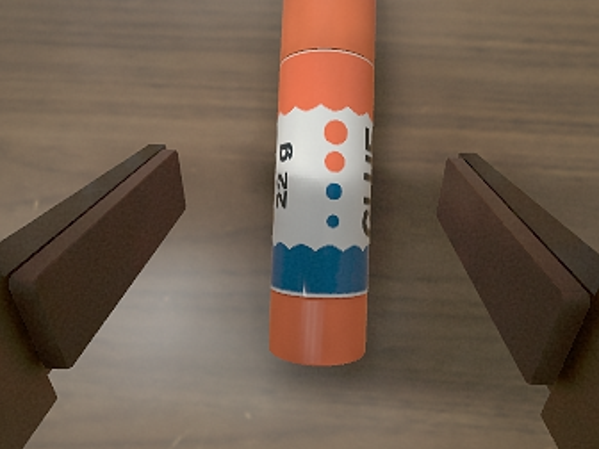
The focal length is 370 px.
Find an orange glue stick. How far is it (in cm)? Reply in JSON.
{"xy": [330, 332], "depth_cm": 9.2}
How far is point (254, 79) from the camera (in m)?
0.123
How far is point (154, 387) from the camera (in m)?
0.119
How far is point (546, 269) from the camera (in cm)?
4.6
